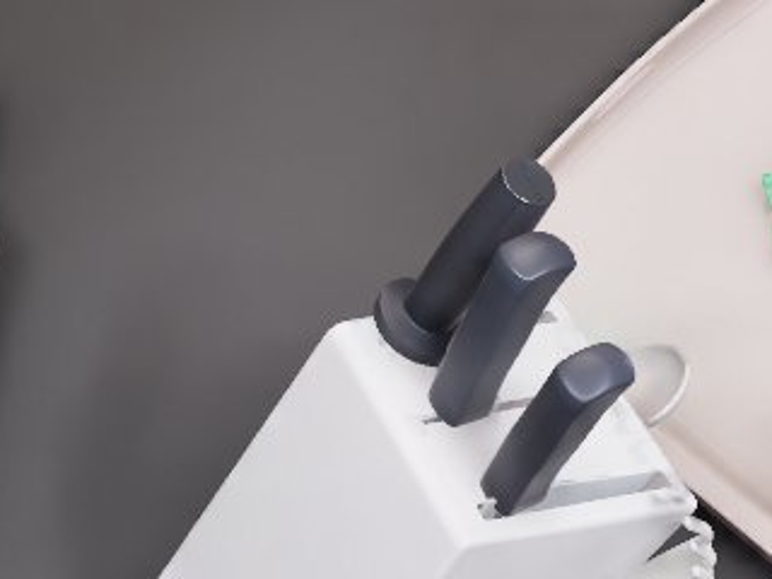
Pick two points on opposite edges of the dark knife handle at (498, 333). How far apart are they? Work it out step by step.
True size ≈ 1.6 cm
Edges: (463, 314), (523, 347)
Apparent size = √((523 - 463)² + (347 - 314)²) = 68 px
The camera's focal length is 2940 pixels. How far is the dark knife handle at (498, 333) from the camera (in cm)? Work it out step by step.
Depth = focal length × true size / apparent size = 2940 × 1.6 / 68 = 69.2 cm
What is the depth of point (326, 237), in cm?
84.8
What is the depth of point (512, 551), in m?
0.674
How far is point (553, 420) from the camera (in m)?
0.635
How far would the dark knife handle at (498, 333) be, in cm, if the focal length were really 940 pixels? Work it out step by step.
Depth = focal length × true size / apparent size = 940 × 1.6 / 68 = 22.1 cm
